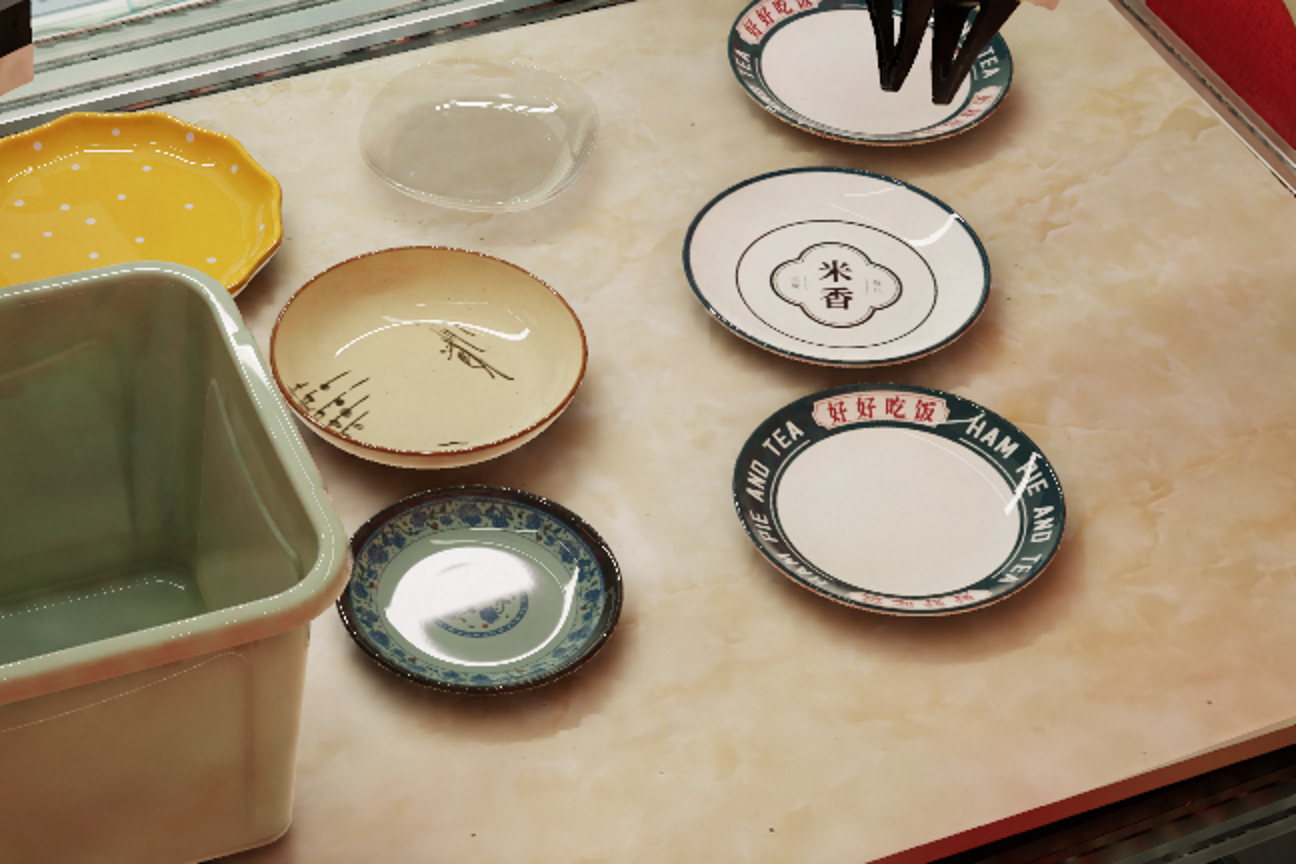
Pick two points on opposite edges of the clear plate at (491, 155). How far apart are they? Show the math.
Actual span ~ 14.1 cm
Opposite edges: (364, 115), (591, 153)
Span in pixels = sqrt((591 - 364)**2 + (153 - 115)**2) = 230 px
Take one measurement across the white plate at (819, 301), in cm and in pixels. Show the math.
Actual span ~ 18.0 cm
Opposite edges: (682, 249), (991, 283)
Span in pixels = sqrt((991 - 682)**2 + (283 - 249)**2) = 311 px
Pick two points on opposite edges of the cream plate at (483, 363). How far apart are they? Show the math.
Actual span ~ 17.6 cm
Opposite edges: (270, 357), (587, 357)
Span in pixels = 587 - 270 = 317 px
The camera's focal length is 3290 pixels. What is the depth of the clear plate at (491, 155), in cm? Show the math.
Depth = focal length * actual span / span in pixels = 3290 * 14.1 / 230 = 201.7 cm
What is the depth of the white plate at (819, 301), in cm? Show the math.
Depth = focal length * actual span / span in pixels = 3290 * 18.0 / 311 = 190.4 cm
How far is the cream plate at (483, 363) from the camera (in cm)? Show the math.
Depth = focal length * actual span / span in pixels = 3290 * 17.6 / 317 = 182.7 cm
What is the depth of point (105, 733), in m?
1.482
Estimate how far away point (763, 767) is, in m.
1.645
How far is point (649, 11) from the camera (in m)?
2.119
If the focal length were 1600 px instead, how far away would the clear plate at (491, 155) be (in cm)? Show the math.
Depth = focal length * actual span / span in pixels = 1600 * 14.1 / 230 = 98.1 cm
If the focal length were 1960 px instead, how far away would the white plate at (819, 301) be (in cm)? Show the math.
Depth = focal length * actual span / span in pixels = 1960 * 18.0 / 311 = 113.4 cm
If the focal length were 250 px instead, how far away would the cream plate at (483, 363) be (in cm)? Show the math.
Depth = focal length * actual span / span in pixels = 250 * 17.6 / 317 = 13.9 cm
